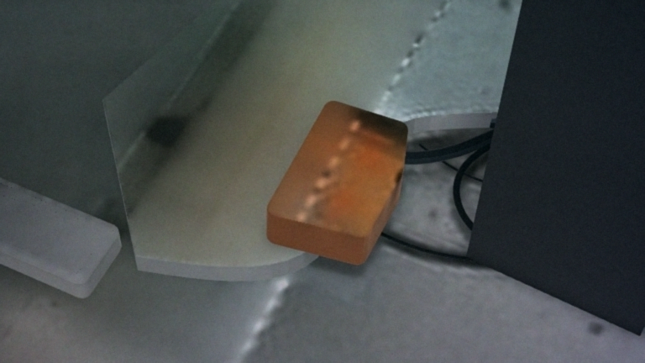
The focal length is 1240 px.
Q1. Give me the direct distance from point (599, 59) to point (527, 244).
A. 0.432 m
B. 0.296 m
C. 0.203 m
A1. C.

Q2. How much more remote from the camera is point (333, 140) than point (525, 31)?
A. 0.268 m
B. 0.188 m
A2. B.

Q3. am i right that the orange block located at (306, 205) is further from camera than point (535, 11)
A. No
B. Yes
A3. B.

